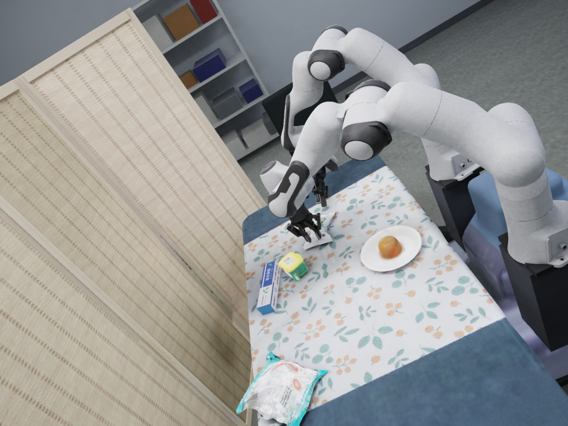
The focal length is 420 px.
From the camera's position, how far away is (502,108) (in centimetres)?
98.2

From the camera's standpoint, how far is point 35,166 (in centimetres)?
142.9

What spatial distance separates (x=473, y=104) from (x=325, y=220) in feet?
2.689

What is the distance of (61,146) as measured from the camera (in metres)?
1.579

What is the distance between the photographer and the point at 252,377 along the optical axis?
2.141 meters

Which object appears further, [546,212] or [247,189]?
[247,189]

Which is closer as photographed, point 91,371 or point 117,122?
point 91,371

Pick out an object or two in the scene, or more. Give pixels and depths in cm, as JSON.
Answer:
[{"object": "white round plate", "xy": [374, 261], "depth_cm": 138.1}, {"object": "amber jelly", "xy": [387, 250], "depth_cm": 133.8}]

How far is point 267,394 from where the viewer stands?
1.139 metres

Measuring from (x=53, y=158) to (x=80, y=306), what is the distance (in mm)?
551

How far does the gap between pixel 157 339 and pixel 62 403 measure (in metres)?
0.500

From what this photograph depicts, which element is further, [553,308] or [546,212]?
[553,308]

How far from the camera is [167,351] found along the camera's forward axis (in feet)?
5.407

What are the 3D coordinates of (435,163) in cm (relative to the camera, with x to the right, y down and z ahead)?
(53.5, -17.7, 149.7)

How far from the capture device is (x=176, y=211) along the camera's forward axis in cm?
193.1

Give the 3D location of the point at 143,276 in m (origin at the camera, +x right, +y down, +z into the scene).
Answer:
(-0.565, 0.257, 1.707)

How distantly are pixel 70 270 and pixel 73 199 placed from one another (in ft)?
0.941

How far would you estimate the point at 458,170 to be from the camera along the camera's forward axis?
58.32 inches
